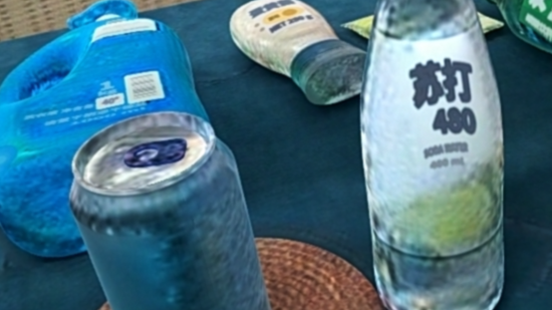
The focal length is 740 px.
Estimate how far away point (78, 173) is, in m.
0.283
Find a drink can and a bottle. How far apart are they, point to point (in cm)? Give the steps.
Drink can: pixel (158, 222), depth ≈ 27.1 cm
Bottle: pixel (420, 263), depth ≈ 34.2 cm
Difference in the image plane ≈ 10.5 cm
Depth difference = 34.2 − 27.1 = 7.1 cm
Distance = √(difference in the image plane² + depth difference²) = √(10.5² + 7.1²) = 12.7 cm
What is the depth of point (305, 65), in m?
0.546
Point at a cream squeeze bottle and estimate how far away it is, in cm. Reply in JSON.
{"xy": [332, 66], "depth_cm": 54.0}
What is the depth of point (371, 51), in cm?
32.0
